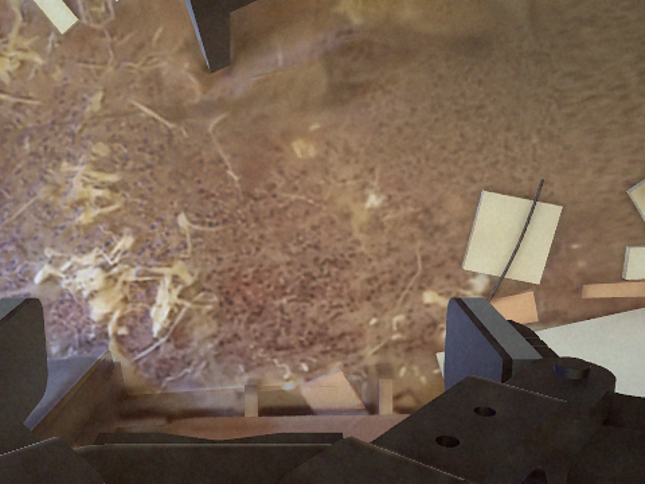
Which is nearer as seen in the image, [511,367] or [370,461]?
[370,461]

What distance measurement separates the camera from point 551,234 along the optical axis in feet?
4.032

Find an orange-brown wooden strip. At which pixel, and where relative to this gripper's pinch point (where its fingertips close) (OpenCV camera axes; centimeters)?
[605,287], offset (51.3, 5.9, 110.3)

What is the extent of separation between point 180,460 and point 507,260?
1.206 meters

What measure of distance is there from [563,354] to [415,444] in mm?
1239

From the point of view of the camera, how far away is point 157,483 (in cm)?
7.5

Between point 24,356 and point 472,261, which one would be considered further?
point 472,261

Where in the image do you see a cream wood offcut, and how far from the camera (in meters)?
(488, 254), 1.234 meters

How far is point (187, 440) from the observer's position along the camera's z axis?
8.6 cm

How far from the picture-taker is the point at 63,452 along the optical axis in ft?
0.210

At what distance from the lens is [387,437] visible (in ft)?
0.241

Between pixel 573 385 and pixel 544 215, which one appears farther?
pixel 544 215

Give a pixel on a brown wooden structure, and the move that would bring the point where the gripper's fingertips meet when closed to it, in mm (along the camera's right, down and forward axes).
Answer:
(106,416), offset (-349, 275, 1010)

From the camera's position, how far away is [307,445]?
84mm

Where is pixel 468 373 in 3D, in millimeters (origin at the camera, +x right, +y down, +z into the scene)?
(27, 25, 132)

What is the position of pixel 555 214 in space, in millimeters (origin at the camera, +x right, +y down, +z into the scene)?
(399, -47, 1221)

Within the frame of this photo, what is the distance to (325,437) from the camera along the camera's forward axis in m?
0.088

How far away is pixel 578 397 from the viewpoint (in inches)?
3.79

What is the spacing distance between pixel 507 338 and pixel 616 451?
27 millimetres

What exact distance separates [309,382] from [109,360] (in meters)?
0.366
